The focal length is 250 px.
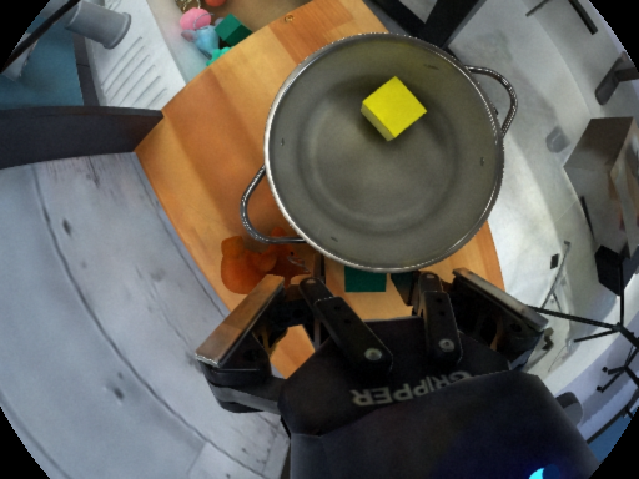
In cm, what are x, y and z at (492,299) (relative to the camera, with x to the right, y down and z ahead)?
(8.0, 2.8, 9.4)

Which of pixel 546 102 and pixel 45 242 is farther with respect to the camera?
pixel 546 102

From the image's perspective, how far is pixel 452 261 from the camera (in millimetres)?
186

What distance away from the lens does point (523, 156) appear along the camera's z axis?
61.8 centimetres

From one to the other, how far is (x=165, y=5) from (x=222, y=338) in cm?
40.0

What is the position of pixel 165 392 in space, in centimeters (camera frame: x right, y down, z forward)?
(-10.5, 10.4, 12.4)

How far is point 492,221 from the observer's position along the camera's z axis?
0.704m

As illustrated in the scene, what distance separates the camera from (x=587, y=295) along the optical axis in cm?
70.8

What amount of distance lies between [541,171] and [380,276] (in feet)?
3.021

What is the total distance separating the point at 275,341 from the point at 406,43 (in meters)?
0.163

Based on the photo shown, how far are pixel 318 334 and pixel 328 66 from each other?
5.41 inches

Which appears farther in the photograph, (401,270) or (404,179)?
(404,179)

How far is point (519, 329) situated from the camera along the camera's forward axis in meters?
0.074

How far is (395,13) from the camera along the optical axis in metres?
0.514

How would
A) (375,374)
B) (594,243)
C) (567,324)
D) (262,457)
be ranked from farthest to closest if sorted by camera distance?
(567,324) → (594,243) → (262,457) → (375,374)

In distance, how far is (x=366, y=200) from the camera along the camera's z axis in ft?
0.590

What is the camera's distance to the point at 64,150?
0.106 meters
